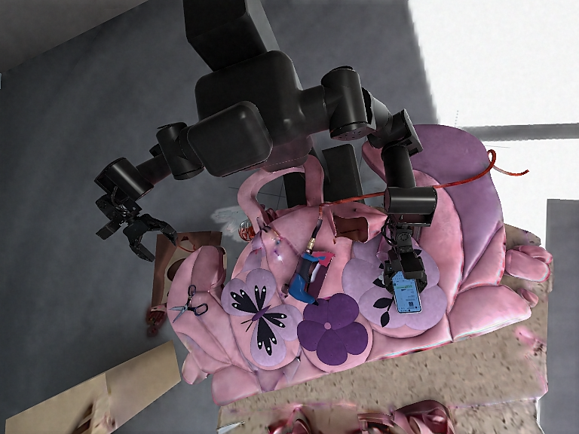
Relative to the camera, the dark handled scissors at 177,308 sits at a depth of 109 cm.
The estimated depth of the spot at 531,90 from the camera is 171 cm.
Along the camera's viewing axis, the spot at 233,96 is 56 cm out.
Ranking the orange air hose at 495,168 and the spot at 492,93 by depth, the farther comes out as the spot at 492,93.
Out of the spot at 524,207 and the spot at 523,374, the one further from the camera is the spot at 524,207.
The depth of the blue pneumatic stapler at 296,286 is 91 cm.
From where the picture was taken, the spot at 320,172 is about 100 cm away.
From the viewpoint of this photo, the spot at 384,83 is 200 cm away.
